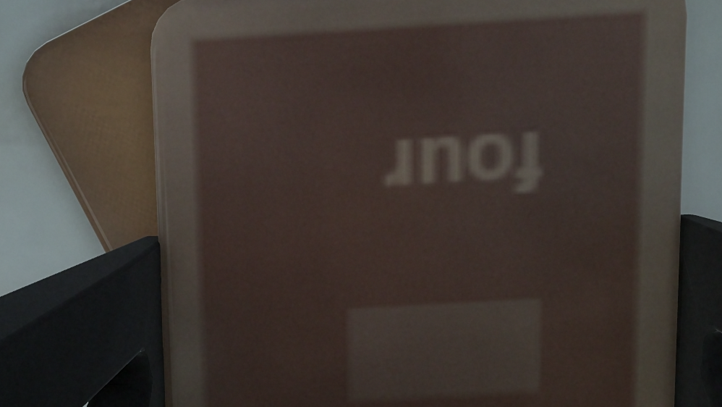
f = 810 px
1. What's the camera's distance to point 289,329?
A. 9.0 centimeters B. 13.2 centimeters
A
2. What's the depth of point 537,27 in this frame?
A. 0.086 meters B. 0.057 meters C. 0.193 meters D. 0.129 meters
A
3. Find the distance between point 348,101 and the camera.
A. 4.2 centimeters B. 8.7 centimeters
B
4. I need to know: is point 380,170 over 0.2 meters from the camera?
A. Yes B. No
B
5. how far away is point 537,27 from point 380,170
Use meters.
0.023 meters
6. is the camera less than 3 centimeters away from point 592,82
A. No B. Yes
A
